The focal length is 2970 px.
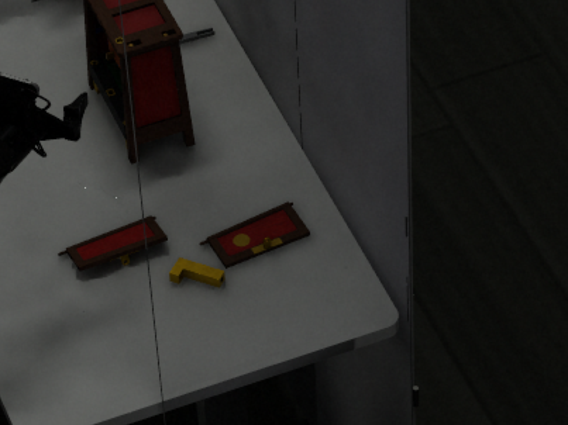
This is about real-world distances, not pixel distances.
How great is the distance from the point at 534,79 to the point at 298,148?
127.8 cm

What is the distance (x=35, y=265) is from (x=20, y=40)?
1.688ft

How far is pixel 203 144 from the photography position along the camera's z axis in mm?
4681

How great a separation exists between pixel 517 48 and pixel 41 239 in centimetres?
163.6

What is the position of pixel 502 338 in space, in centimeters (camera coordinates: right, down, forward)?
(39.5, 22.8, 536.9)

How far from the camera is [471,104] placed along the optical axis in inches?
228.31

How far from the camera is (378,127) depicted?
4.245 m

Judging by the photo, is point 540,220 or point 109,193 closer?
point 109,193

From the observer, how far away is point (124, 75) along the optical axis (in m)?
4.531

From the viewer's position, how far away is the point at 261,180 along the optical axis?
4618 mm

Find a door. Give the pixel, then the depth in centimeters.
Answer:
(126,234), 453.2 centimeters

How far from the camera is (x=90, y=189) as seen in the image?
4.622 meters

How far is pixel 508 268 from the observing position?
5.490 meters

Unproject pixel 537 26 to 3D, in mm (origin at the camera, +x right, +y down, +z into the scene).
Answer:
(508, -374, 5950)

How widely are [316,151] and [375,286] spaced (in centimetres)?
26.4

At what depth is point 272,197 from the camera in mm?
4591

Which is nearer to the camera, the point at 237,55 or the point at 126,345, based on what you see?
the point at 126,345

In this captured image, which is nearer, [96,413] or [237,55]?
[96,413]
